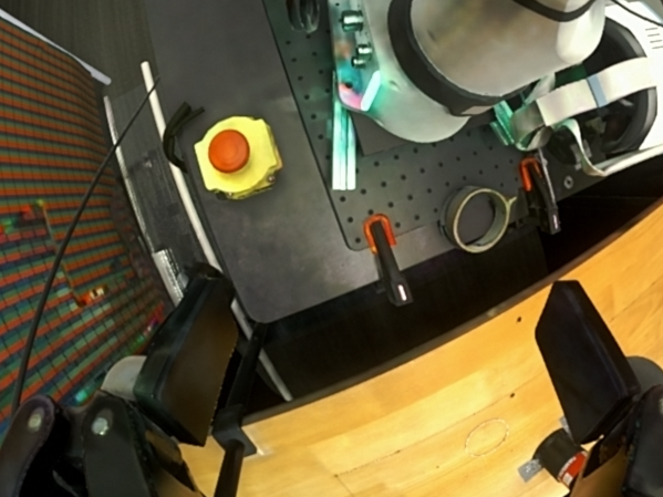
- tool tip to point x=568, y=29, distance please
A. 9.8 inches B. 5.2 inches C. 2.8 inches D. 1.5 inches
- B.
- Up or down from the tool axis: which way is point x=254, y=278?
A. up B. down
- B.
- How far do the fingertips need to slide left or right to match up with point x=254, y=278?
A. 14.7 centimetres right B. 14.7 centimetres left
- B.
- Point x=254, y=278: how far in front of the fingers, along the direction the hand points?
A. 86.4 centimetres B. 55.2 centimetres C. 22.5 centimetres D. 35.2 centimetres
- C.
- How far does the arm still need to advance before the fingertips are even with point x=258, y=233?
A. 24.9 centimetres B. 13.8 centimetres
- A.
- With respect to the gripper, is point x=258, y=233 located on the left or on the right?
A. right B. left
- B.
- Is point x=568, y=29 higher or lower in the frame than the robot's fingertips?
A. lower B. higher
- B.
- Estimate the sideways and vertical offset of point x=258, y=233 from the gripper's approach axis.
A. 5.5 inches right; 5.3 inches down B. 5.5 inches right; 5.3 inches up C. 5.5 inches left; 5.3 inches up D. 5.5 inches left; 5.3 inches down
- D.
